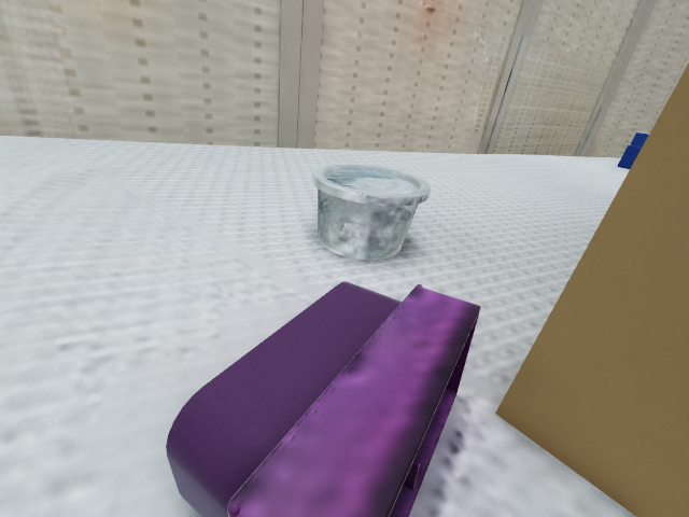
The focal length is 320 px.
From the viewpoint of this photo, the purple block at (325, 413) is 5cm away.
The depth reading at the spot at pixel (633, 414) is 7cm.
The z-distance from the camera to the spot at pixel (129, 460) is 7cm.
